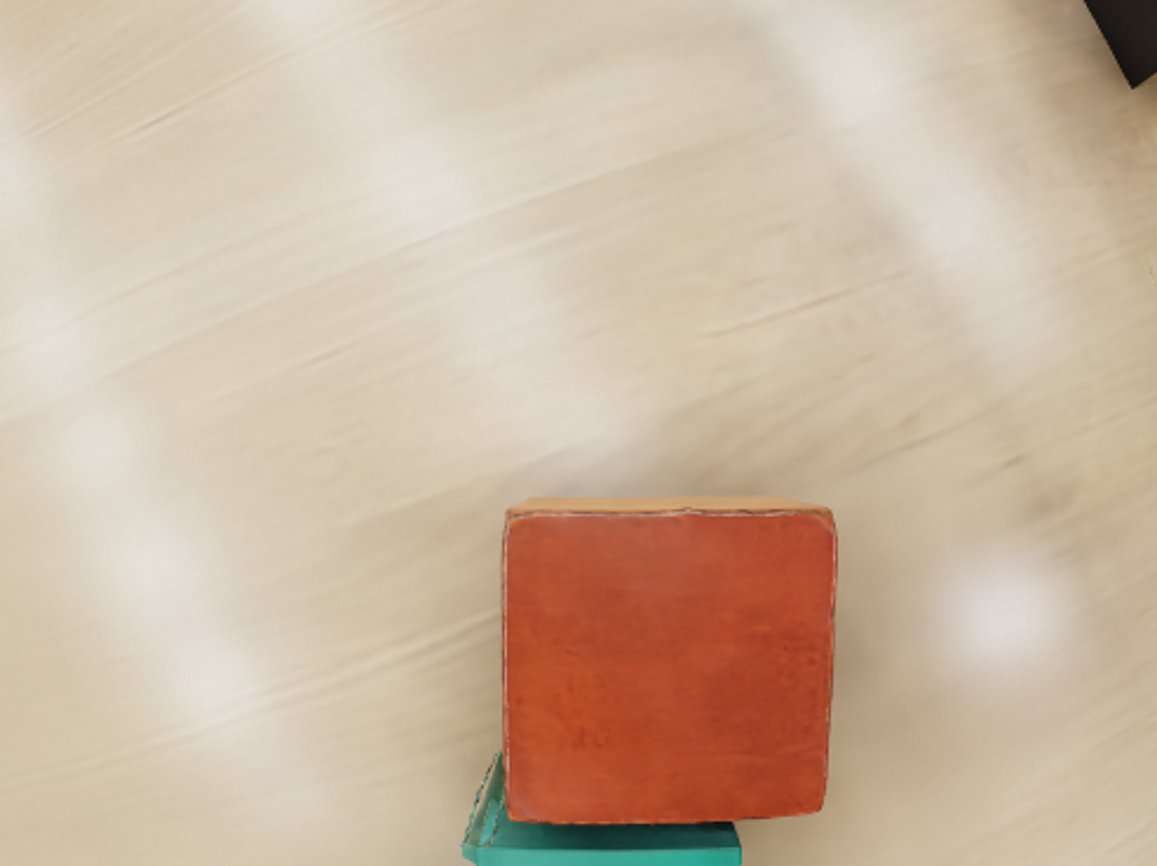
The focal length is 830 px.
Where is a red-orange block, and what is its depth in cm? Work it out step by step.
Pixel: (637, 658)
Opposite edges: (502, 660), (833, 660)
Size in the image = 833 − 502 = 331 px
Physical size ≈ 5.0 cm
Depth = focal length × physical size / size in the image = 830 × 5.0 / 331 = 12.5 cm
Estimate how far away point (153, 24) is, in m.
0.178
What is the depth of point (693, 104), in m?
0.179
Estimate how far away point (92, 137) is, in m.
0.175
